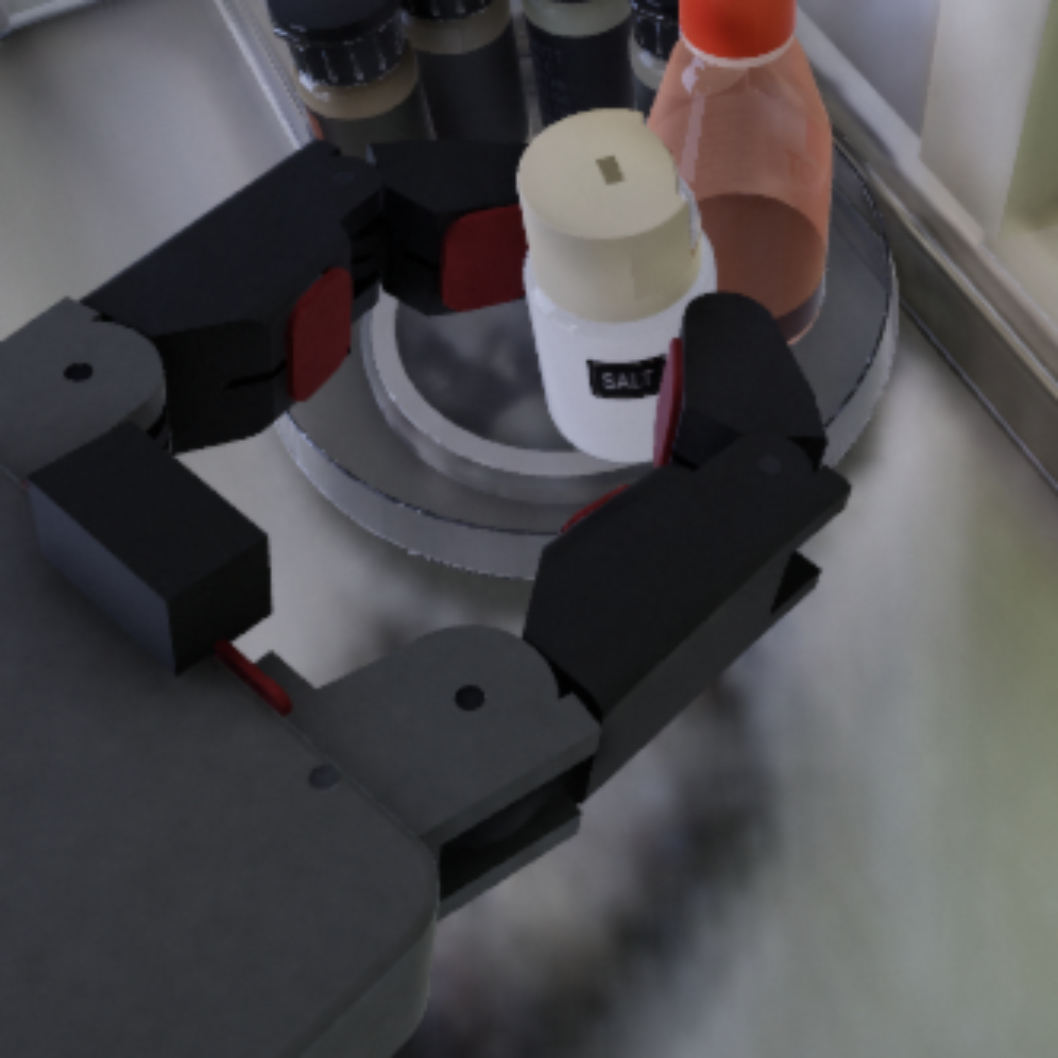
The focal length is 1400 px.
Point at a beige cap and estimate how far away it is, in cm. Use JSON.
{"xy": [613, 211], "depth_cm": 35.0}
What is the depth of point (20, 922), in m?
0.223
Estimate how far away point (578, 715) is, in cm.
27.3
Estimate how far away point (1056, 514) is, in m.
0.454
